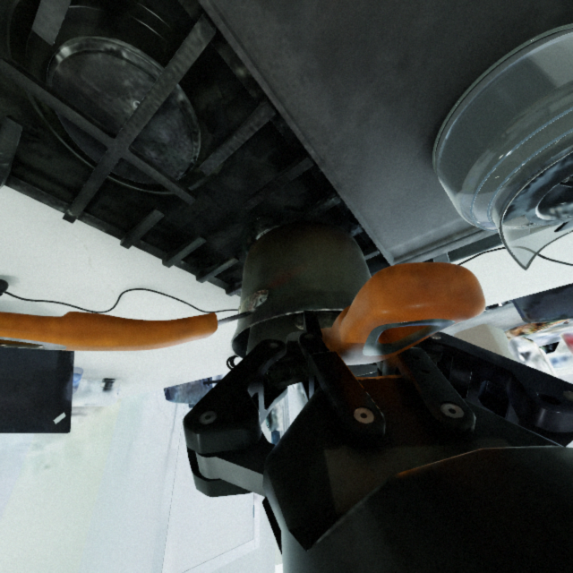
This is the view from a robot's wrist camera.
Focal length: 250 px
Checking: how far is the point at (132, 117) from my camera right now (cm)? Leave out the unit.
19.6
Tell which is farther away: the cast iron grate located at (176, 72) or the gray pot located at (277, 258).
gray pot
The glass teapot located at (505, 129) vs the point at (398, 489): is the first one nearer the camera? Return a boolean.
false
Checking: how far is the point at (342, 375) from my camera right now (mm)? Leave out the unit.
89
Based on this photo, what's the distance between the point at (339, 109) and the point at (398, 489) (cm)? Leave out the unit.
24.3
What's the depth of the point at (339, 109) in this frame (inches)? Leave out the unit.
8.0
